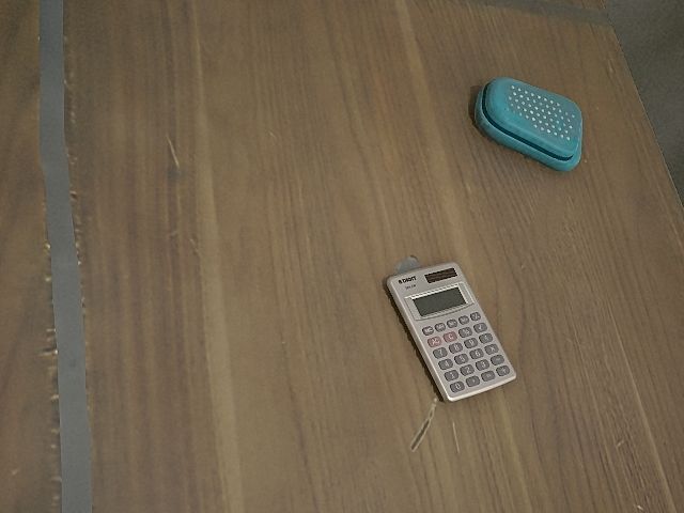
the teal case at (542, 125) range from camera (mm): 669
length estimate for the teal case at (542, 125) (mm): 86
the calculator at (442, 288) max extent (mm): 88
